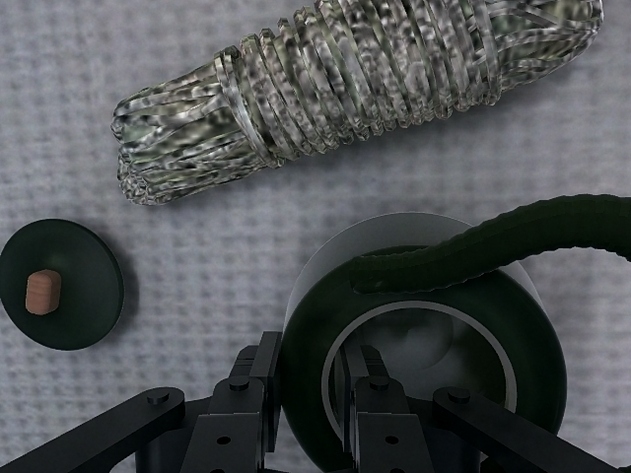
**Question:** Which is the more faraway one, the spot at pixel [563, 144] or the spot at pixel [110, 395]?
**Answer:** spot at pixel [110, 395]

**Question:** Is the dark green teapot lid near [46, 296] less than 400 mm away from where the picture was taken? Answer yes or no.
**Answer:** yes

**Question:** depth check: the spot at pixel [469, 178] vs the spot at pixel [600, 17], which is farther
**Answer:** spot at pixel [469, 178]

**Question:** How long would a straight line from the dark green teapot lid near [46, 296] to the spot at pixel [614, 17] be, in mm? Digits only.
**Answer:** 249

**Question:** What's the camera depth reading for the spot at pixel [614, 17], in mm? Digits only.
**Answer:** 166

